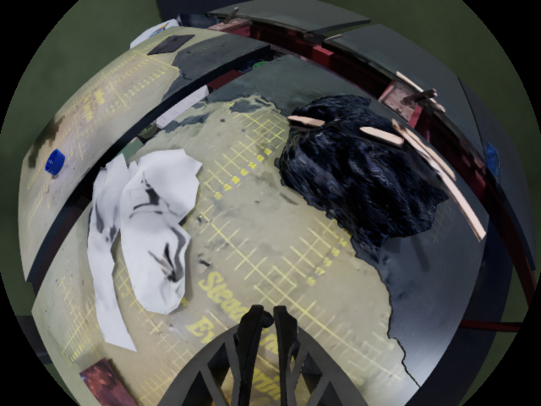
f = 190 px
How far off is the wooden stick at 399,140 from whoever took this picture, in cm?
Roughly 10.9 centimeters
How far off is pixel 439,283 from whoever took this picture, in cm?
Roughly 12.5 centimeters
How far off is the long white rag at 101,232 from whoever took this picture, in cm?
Roughly 13.3 centimeters
